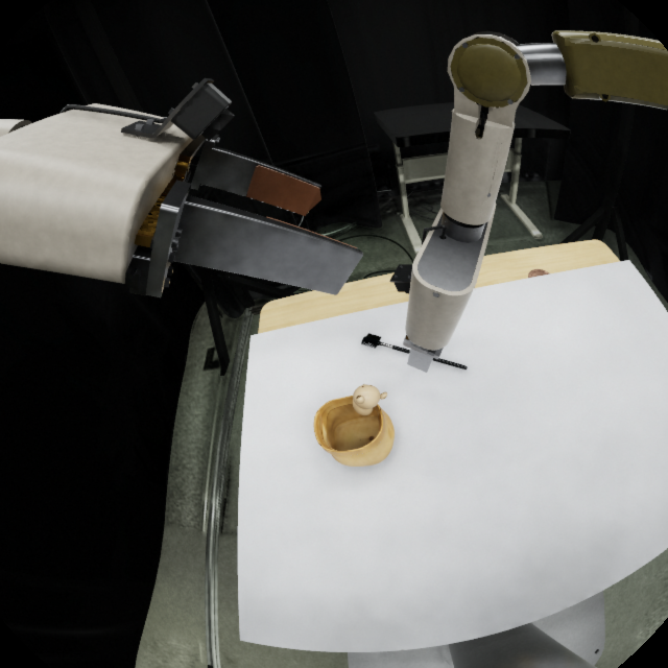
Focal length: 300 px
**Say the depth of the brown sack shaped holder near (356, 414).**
37.4 cm

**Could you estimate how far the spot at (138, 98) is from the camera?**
72.6 cm

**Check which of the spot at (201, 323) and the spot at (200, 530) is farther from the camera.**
The spot at (201, 323)

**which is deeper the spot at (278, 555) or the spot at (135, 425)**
The spot at (135, 425)

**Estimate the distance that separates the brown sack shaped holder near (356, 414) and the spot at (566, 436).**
28.4 cm

